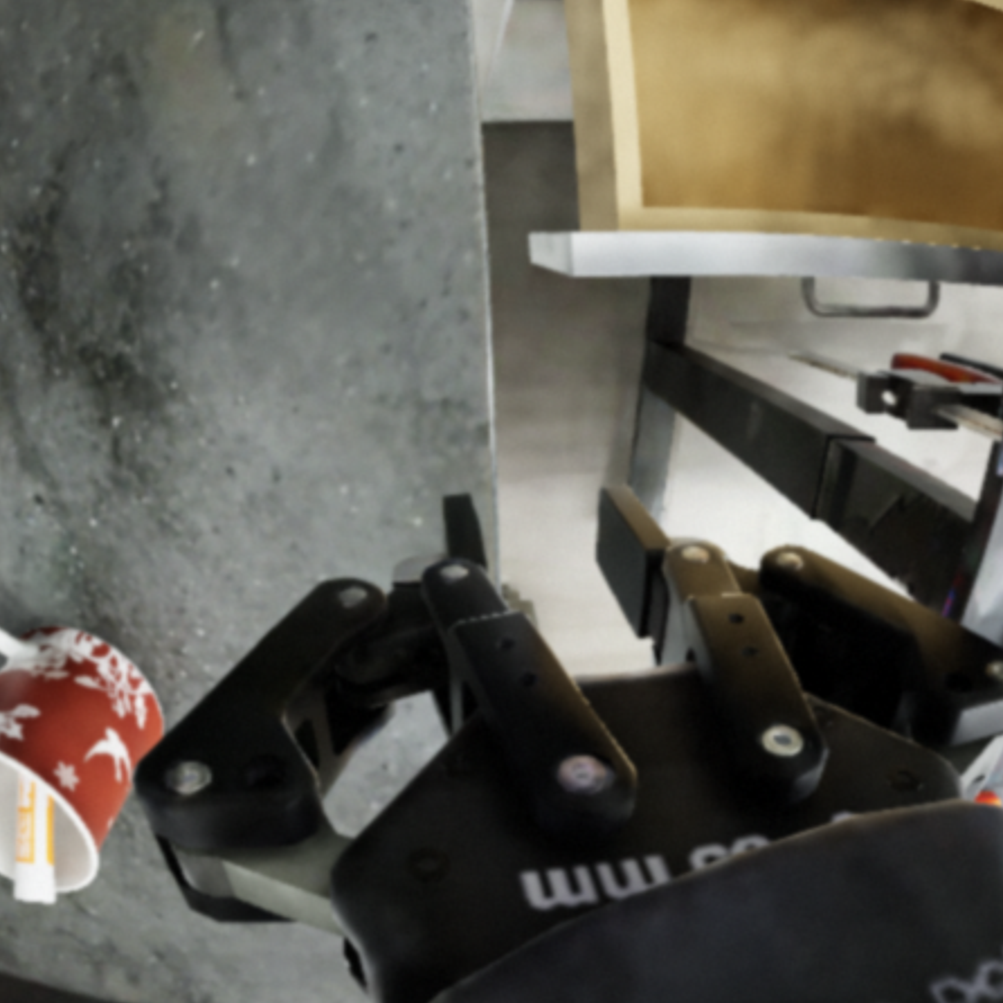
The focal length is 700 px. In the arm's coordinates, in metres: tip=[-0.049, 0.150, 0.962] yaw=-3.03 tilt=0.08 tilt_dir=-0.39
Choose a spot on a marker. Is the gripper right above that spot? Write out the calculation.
Marker: pixel (30, 835)
Spot straight below the gripper: (463, 280)
Error right in the picture ≈ -0.210 m
Error up in the picture ≈ -0.156 m
Picture right, in the arm's axes = (cos(yaw), sin(yaw)) = (cos(-3.03), sin(-3.03)) = (-0.994, -0.111)
Picture up, in the arm's axes = (-sin(yaw), cos(yaw)) = (0.111, -0.994)
Move = error right × picture right + error up × picture up = -0.210 × (-0.994, -0.111) + (-0.156) × (0.111, -0.994) = (0.191, 0.178) m
Target = tip + move = (-0.049, 0.150) + (0.191, 0.178) = (0.142, 0.328) m
Distance to move = √(0.191² + 0.178²) = 0.261 m
Lined up (within 0.02 m)? 0.261 ≥ 0.02, so no
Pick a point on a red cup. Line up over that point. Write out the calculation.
Red cup: pixel (79, 714)
Spot straight below the gripper: (463, 280)
Error right in the picture ≈ -0.184 m
Error up in the picture ≈ -0.111 m
Picture right, in the arm's axes = (cos(yaw), sin(yaw)) = (cos(-3.03), sin(-3.03)) = (-0.994, -0.111)
Picture up, in the arm's axes = (-sin(yaw), cos(yaw)) = (0.111, -0.994)
Move = error right × picture right + error up × picture up = -0.184 × (-0.994, -0.111) + (-0.111) × (0.111, -0.994) = (0.171, 0.131) m
Target = tip + move = (-0.049, 0.150) + (0.171, 0.131) = (0.122, 0.281) m
Distance to move = √(0.171² + 0.131²) = 0.215 m
Already lined up (within 0.02 m)? 0.215 ≥ 0.02, so no
